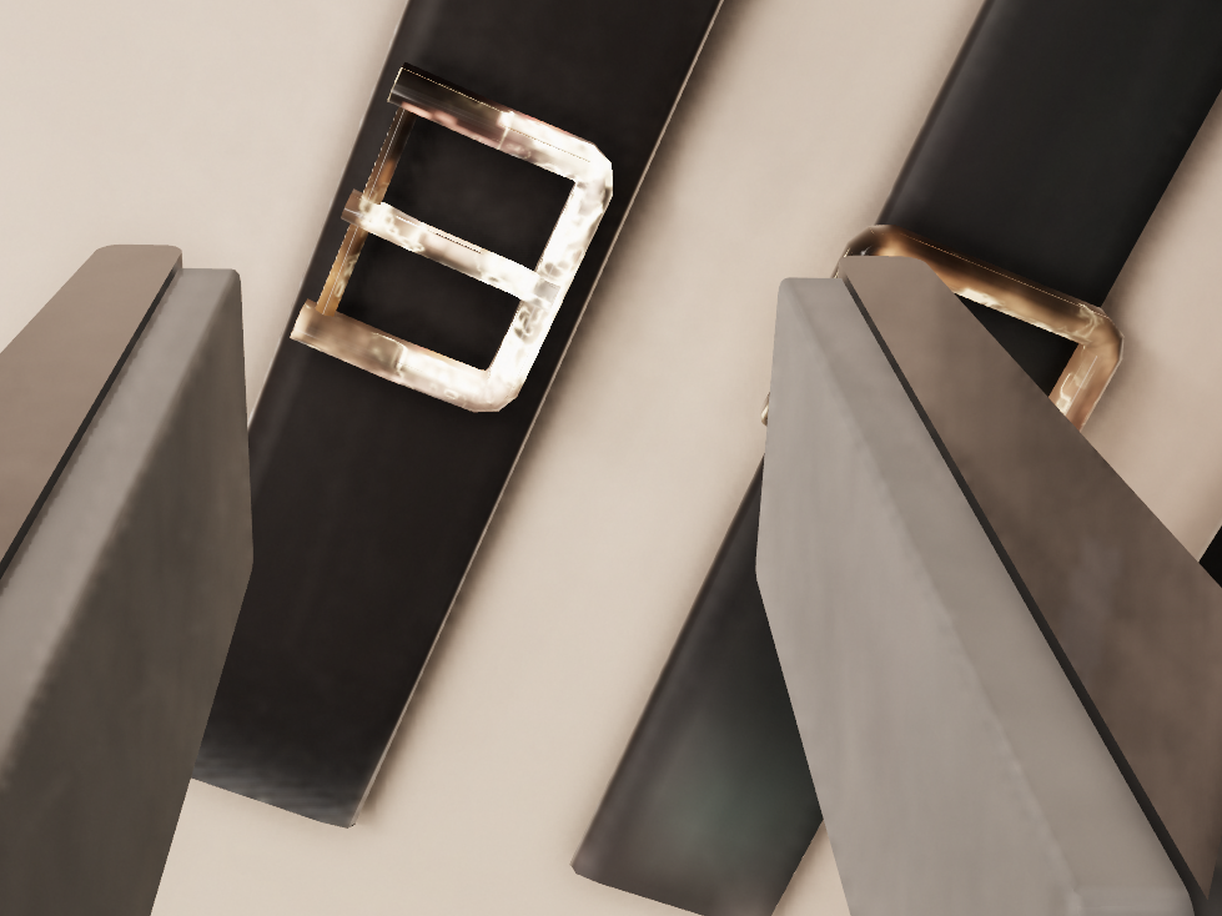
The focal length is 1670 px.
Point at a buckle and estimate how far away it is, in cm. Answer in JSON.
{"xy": [547, 283], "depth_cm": 13.0}
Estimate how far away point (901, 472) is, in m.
0.06
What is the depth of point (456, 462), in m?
0.14
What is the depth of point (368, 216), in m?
0.13
